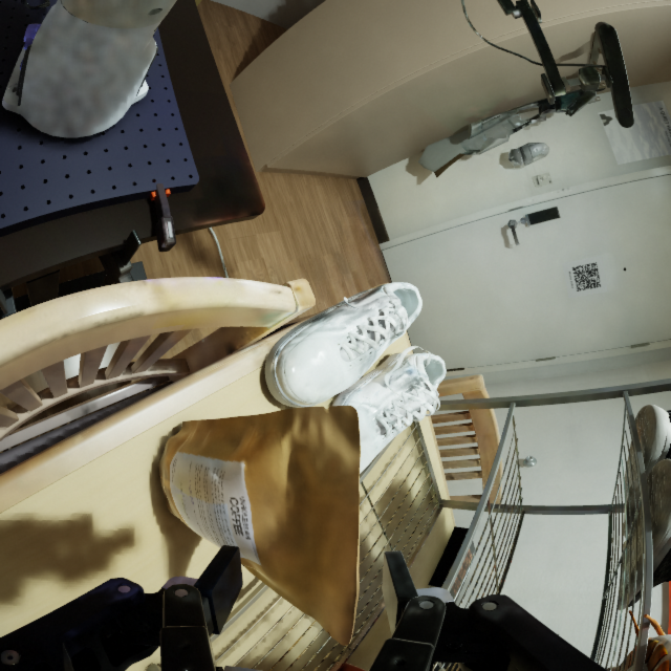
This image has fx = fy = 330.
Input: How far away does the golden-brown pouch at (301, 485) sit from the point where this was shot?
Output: 0.183 m
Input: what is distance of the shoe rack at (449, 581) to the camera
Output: 0.243 m
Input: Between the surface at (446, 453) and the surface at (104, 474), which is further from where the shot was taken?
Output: the surface at (446, 453)
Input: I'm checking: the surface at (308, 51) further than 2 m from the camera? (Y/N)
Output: N
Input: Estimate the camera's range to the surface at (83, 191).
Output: 0.243 m
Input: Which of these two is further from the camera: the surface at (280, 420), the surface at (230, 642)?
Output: the surface at (230, 642)
